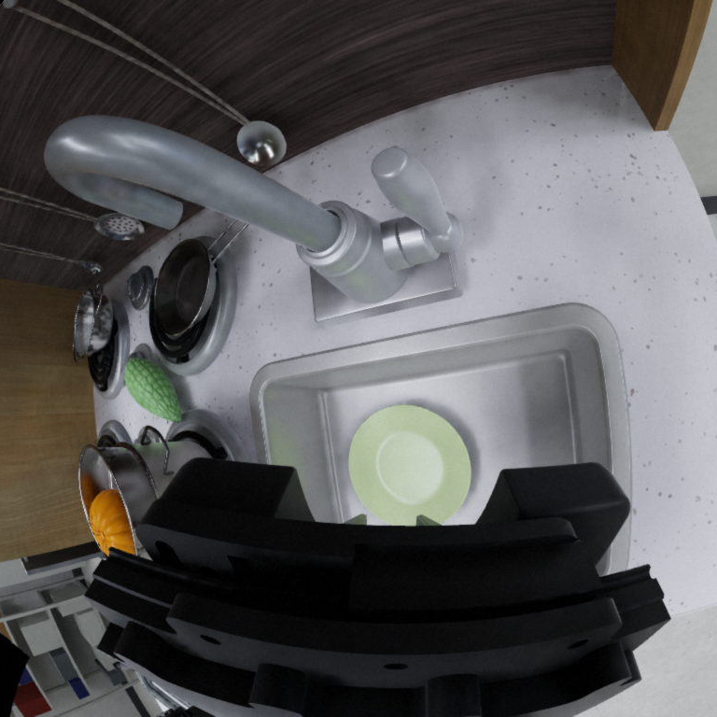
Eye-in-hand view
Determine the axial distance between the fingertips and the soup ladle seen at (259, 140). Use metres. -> Approx. 0.134 metres.
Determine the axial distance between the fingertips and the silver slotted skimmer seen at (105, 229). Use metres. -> Approx. 0.161 metres.
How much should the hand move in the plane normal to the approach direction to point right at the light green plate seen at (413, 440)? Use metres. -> 0.016 metres right, then 0.034 metres down.
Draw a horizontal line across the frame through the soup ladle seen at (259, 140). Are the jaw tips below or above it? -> Below.
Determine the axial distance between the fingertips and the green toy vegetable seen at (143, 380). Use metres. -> Approx. 0.120 metres.
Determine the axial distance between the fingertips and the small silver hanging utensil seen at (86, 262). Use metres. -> Approx. 0.200 metres.
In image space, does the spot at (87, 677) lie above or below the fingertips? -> Below.
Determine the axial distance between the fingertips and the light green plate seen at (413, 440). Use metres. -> Approx. 0.110 metres.
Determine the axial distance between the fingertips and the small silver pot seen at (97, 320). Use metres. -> Approx. 0.179 metres.
